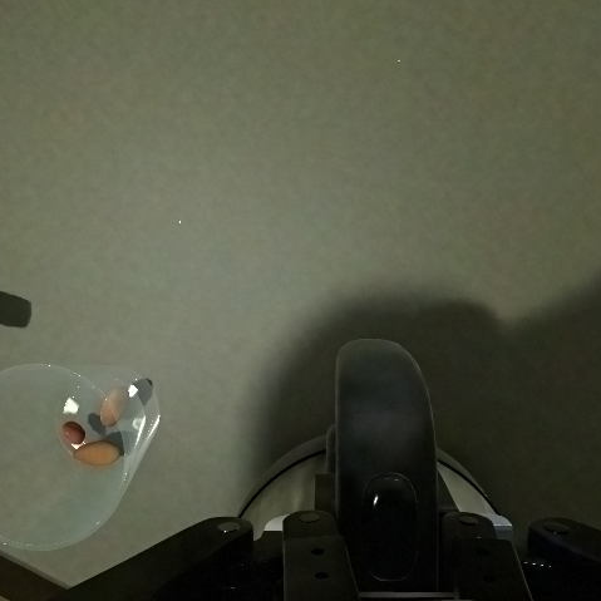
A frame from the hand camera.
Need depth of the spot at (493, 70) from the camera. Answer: The spot at (493, 70) sits about 33.1 cm away.
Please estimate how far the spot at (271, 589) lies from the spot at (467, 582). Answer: Best guess: 5.1 cm.
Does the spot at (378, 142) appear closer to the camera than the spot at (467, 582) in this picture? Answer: no
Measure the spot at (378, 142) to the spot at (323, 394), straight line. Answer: The distance is about 13.5 cm.
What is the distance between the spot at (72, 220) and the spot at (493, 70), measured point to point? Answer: Roughly 23.5 cm in a straight line.
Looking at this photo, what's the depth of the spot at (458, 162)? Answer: Depth: 33.5 cm.
